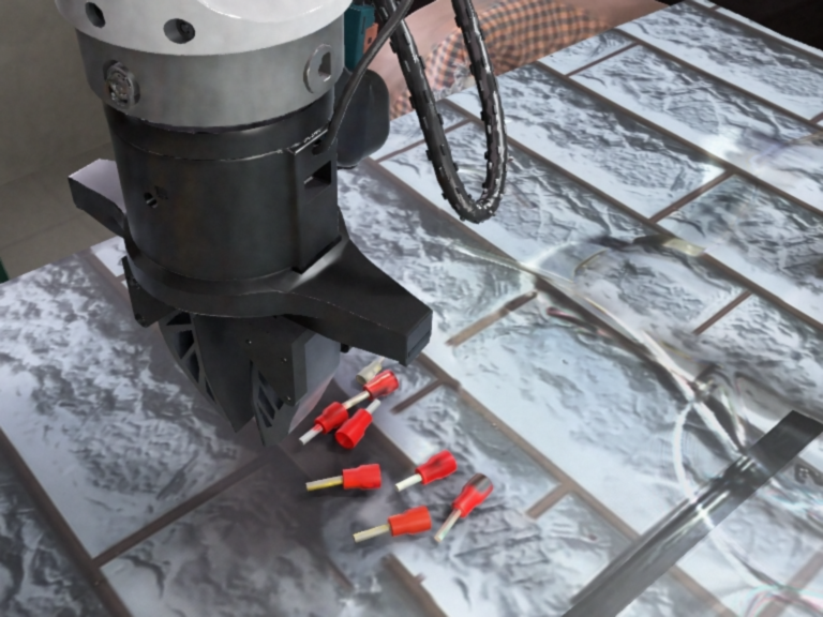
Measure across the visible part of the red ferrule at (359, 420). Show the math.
True span: about 2.8 cm
Edge pixels: (340, 444), (378, 399)
Apparent span = sqrt((378 - 340)^2 + (444 - 399)^2) = 59 px
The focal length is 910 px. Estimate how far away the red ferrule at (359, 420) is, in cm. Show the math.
Depth = focal length * true span / apparent span = 910 * 2.8 / 59 = 43.2 cm
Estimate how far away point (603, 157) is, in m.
0.61
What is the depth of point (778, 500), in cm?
40.7
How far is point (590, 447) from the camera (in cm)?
42.6
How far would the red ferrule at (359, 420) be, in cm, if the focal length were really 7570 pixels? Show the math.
Depth = focal length * true span / apparent span = 7570 * 2.8 / 59 = 359.3 cm
